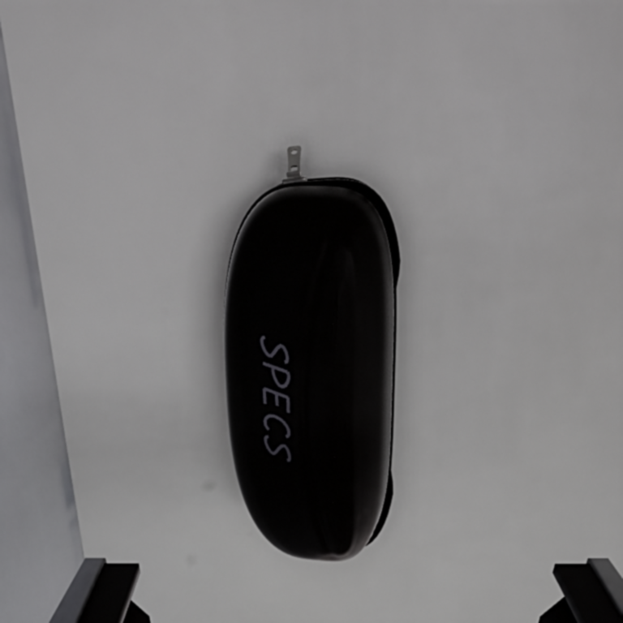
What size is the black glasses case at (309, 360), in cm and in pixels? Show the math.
True span: about 15.5 cm
Edges: (303, 558), (315, 178)
Span in the image = sqrt((315 - 303)^2 + (558 - 178)^2) = 380 px
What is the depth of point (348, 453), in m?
0.190
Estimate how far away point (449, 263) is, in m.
0.219
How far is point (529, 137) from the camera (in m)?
0.202
